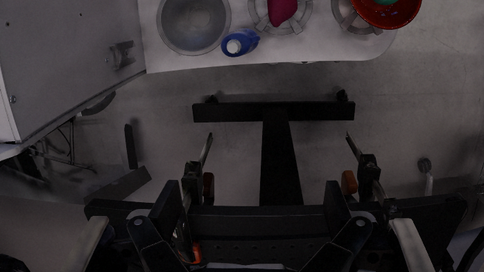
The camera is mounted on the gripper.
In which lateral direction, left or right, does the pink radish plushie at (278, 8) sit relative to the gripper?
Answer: right
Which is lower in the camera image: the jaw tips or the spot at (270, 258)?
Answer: the spot at (270, 258)
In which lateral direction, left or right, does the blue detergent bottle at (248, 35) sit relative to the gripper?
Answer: left
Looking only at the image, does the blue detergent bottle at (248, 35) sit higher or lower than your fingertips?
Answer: higher
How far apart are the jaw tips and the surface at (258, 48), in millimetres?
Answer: roughly 435 mm
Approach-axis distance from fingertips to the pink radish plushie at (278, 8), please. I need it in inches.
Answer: roughly 14.4 in
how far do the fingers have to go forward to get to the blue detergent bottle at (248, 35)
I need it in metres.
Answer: roughly 0.356 m
